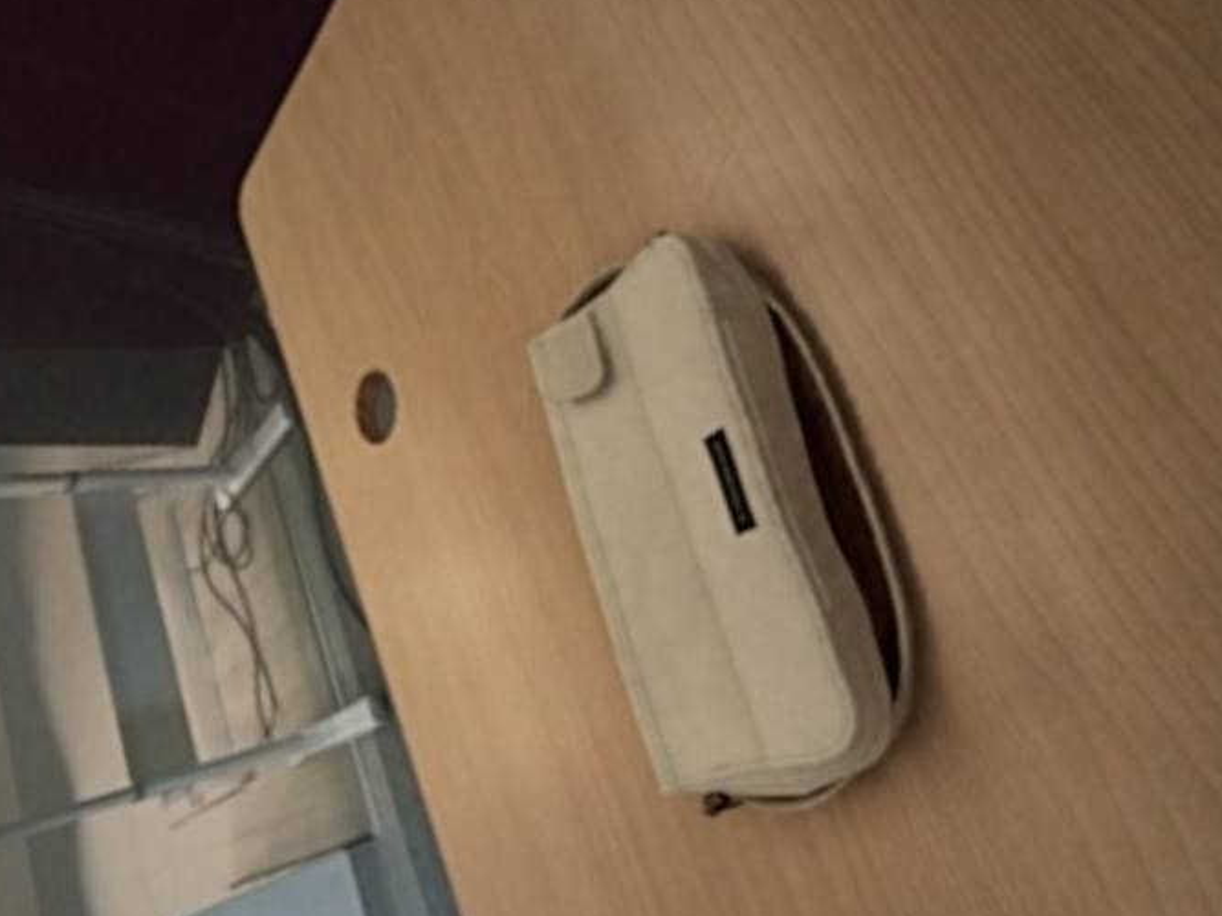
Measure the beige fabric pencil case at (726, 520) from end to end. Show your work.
Physical size ≈ 22.0 cm
Edge pixels: (641, 252), (817, 802)
Size in pixels = √((817 − 641)² + (802 − 252)²) = 577 px
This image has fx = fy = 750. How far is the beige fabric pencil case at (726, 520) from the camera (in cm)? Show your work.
Distance = focal length × physical size ÷ size in pixels = 750 × 22.0 ÷ 577 = 28.6 cm
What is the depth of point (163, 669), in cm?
173.6
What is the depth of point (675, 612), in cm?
30.0
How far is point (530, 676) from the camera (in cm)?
41.3
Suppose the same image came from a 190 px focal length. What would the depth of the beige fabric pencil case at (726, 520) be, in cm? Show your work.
Distance = focal length × physical size ÷ size in pixels = 190 × 22.0 ÷ 577 = 7.2 cm
